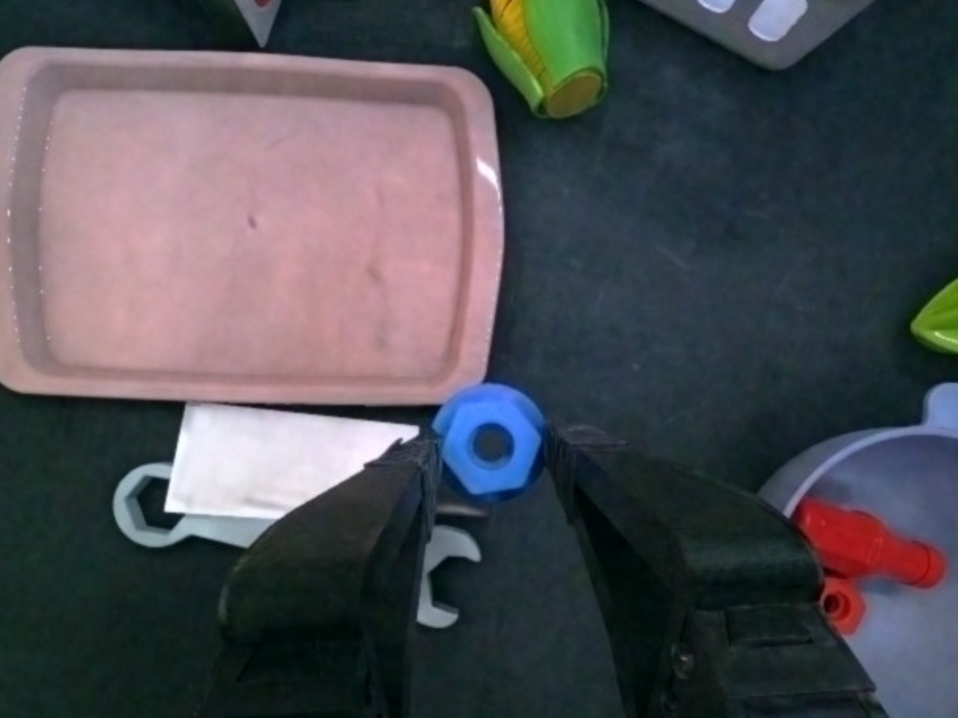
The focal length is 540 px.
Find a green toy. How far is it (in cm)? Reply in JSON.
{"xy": [530, 90], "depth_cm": 22.3}
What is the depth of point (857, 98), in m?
0.254
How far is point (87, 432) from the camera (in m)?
0.243
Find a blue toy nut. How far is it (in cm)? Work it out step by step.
Pixel: (463, 426)
Edge pixels: (481, 384), (502, 501)
Apparent size = sqrt((502 - 481)^2 + (501 - 384)^2) = 119 px
True size: about 3.4 cm
Depth = focal length * true size / apparent size = 540 * 3.4 / 119 = 15.4 cm
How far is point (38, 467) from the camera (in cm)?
24.3
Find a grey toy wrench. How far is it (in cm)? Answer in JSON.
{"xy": [152, 538], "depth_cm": 23.4}
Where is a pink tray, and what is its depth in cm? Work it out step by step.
Pixel: (147, 231)
Edge pixels: (234, 403), (243, 52)
Apparent size = sqrt((243 - 234)^2 + (403 - 52)^2) = 351 px
True size: about 15.1 cm
Depth = focal length * true size / apparent size = 540 * 15.1 / 351 = 23.2 cm
